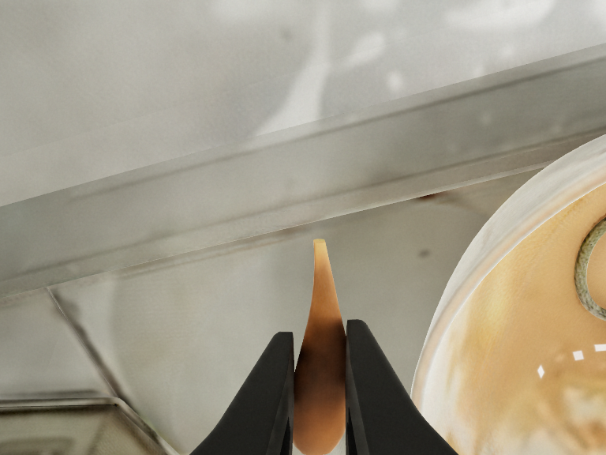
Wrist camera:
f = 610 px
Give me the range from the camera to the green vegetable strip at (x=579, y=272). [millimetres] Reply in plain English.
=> Depth: 220 mm.
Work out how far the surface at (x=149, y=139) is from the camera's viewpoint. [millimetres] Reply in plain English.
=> Its depth is about 216 mm.
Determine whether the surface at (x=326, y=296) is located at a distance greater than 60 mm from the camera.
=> Yep
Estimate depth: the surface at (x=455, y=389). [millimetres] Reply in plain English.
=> 200 mm, roughly.
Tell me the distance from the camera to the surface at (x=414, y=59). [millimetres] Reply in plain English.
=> The camera is 196 mm from the surface at (x=414, y=59).
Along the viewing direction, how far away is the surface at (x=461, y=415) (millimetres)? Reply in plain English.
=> 202 mm, roughly.
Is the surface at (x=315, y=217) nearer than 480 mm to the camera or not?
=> Yep
